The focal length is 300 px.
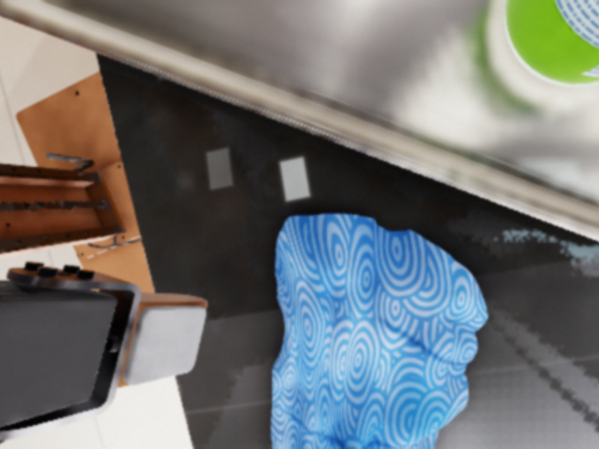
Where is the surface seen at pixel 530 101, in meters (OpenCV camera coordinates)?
(0.127, -0.067, 0.159)

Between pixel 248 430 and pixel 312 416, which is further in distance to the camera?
pixel 248 430

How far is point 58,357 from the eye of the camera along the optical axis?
0.253 ft

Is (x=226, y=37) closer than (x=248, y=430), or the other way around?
(x=226, y=37)

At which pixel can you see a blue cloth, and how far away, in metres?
(366, 295), 0.163 metres

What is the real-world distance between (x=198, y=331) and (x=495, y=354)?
171 millimetres

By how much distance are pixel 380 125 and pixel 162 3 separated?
0.484 ft

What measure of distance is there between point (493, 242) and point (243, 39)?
0.612 feet

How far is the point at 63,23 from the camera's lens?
168mm

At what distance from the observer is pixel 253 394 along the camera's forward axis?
19.9 cm

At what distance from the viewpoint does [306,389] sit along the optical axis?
174 millimetres

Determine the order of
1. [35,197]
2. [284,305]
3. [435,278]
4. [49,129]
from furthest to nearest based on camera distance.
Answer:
[49,129]
[35,197]
[284,305]
[435,278]

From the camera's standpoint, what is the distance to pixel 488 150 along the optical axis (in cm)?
16.4

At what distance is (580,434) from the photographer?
17.2 centimetres

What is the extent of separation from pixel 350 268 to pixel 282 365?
6.9cm

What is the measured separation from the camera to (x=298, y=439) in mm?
183

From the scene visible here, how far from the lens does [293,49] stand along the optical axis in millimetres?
175

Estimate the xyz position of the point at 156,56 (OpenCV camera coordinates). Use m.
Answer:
(-0.074, -0.087, 0.162)
